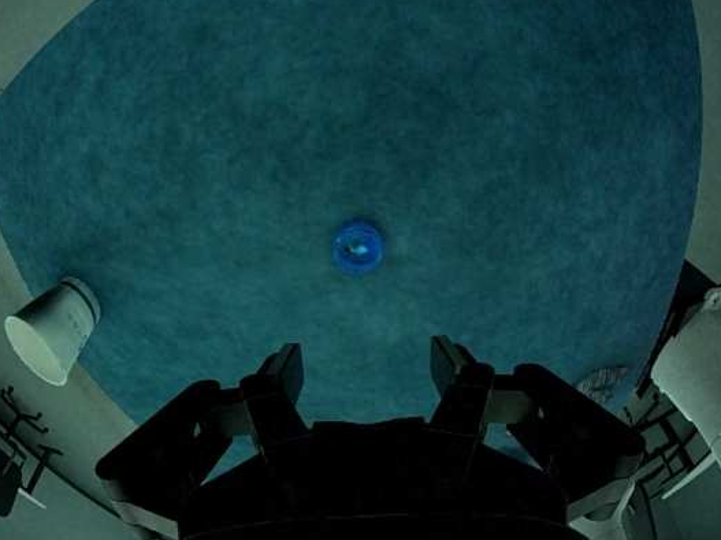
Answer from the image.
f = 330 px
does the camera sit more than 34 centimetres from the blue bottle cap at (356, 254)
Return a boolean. false
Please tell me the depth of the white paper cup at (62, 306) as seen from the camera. The camera is 18.4 centimetres from the white paper cup at (62, 306).
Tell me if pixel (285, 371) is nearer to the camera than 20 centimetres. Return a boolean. true
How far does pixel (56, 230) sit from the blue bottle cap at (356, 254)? ~25.7 centimetres
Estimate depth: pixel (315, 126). I'd say 17.1 centimetres.
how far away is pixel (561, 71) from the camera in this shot 15.1 centimetres from the camera.
